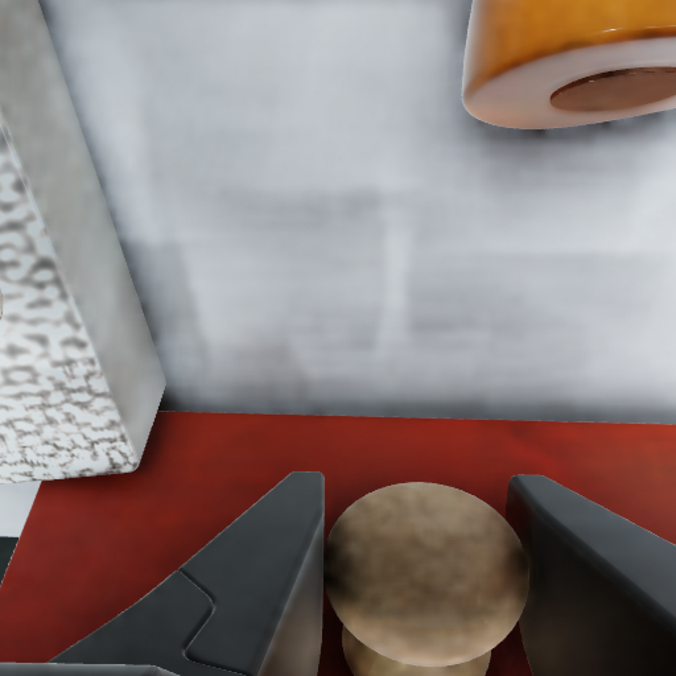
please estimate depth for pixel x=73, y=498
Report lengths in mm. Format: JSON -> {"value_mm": 125}
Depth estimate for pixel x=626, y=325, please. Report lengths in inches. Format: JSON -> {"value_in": 5.4}
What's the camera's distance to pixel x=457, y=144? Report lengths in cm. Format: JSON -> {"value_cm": 11.8}
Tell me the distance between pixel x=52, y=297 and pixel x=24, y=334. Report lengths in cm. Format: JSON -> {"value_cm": 0.8}
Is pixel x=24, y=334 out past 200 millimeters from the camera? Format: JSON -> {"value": false}
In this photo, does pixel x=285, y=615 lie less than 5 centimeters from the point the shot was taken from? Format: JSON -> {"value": false}
